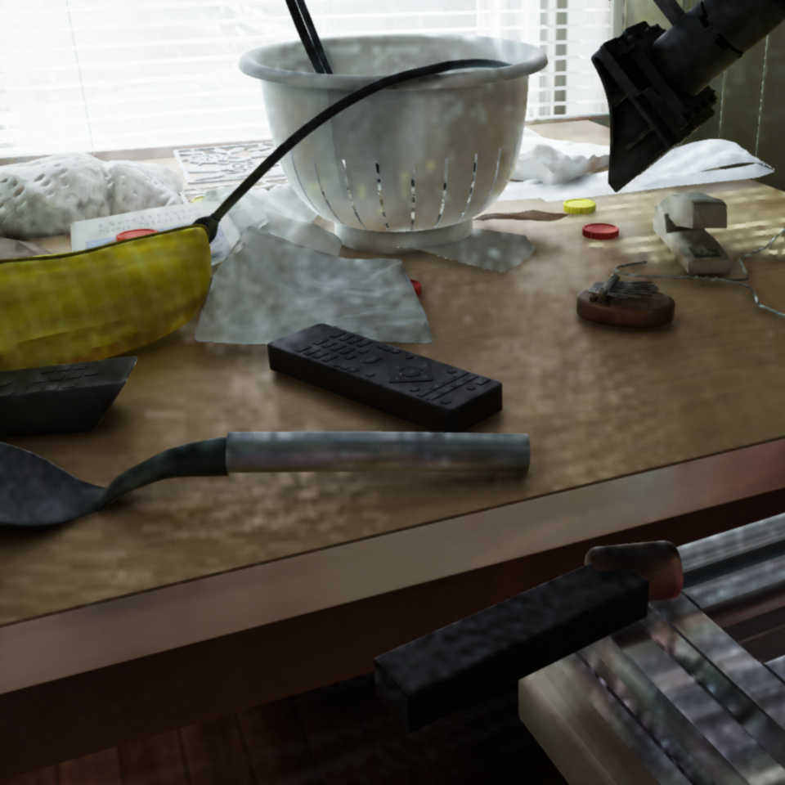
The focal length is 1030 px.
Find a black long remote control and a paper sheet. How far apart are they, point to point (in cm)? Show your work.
Black long remote control: pixel (321, 345), depth ~ 66.5 cm
Paper sheet: pixel (334, 296), depth ~ 76.8 cm
Offset across the image ~ 4.3 cm
Depth offset = 76.8 - 66.5 = 10.3 cm
Straight-line distance = sqrt(offset across the image**2 + depth offset**2) = sqrt(4.3**2 + 10.3**2) = 11.2 cm
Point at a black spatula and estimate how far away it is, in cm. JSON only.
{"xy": [48, 500], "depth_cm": 52.0}
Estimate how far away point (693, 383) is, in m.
0.657
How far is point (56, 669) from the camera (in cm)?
45.7
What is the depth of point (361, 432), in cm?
53.4
